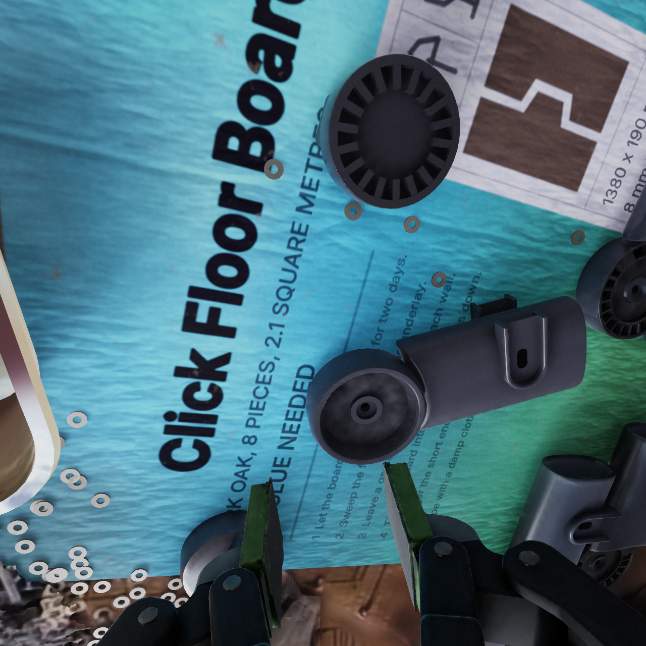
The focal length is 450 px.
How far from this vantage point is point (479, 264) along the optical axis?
0.264m

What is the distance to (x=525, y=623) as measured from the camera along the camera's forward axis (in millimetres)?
103

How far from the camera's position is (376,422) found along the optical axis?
0.256 meters

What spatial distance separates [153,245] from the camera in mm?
211

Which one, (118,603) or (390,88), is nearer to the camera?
(390,88)

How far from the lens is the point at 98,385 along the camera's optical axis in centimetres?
22.6

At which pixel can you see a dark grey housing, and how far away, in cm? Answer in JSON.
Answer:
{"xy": [537, 346], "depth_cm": 24.8}

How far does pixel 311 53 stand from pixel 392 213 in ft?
0.275

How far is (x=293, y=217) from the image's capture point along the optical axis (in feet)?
0.736

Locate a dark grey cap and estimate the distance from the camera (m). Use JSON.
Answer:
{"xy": [407, 114], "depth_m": 0.198}

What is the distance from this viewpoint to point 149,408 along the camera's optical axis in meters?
0.238

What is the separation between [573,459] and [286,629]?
0.239 m

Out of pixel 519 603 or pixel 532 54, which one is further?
pixel 532 54

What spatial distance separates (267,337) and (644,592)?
0.479 metres

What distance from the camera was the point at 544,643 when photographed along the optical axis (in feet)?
0.342

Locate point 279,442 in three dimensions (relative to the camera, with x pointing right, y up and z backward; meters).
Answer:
(-0.026, -0.071, -0.267)

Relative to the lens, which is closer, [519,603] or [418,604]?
[519,603]

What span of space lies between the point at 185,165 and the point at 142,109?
0.027 m

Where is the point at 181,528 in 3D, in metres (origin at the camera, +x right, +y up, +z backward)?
(-0.084, -0.122, -0.269)
